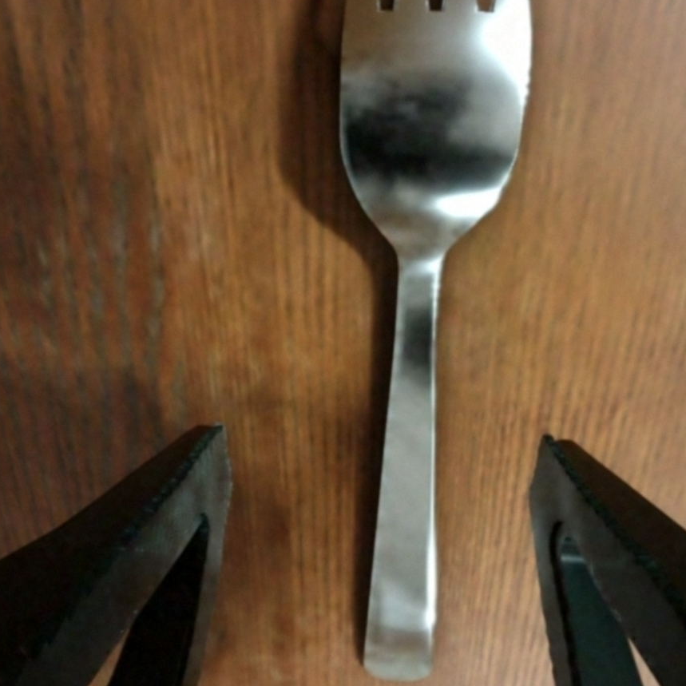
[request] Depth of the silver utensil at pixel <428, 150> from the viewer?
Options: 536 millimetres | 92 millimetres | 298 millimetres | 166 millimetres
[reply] 92 millimetres
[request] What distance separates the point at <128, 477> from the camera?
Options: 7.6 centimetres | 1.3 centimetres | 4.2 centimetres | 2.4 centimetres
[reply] 7.6 centimetres
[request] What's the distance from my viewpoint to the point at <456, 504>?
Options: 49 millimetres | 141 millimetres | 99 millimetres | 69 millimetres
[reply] 141 millimetres
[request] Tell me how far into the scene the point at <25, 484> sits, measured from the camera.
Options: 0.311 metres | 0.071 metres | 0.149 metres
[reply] 0.149 metres
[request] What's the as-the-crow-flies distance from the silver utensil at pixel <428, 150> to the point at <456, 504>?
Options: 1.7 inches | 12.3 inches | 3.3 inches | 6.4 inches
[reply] 3.3 inches
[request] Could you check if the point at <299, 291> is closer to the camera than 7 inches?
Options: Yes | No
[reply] Yes
